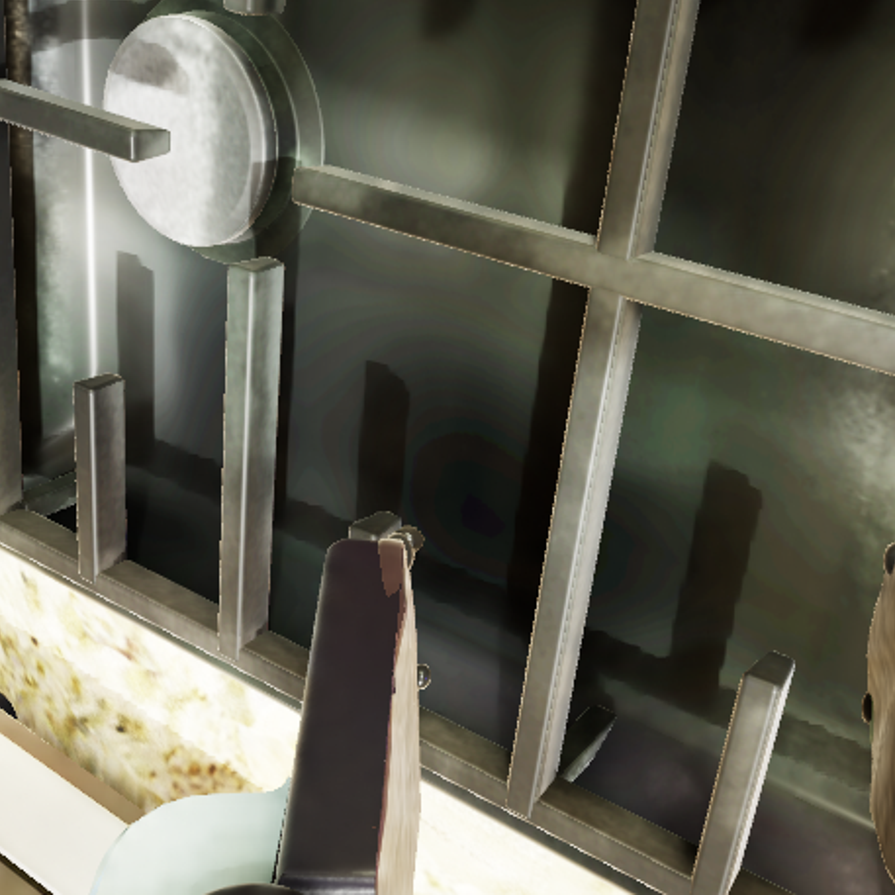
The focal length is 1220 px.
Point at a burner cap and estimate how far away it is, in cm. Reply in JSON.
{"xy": [202, 81], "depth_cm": 32.2}
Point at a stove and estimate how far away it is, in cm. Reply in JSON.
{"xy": [676, 862], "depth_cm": 27.2}
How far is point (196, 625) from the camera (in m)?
0.334
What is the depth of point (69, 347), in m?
0.395
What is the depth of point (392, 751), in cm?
8.7
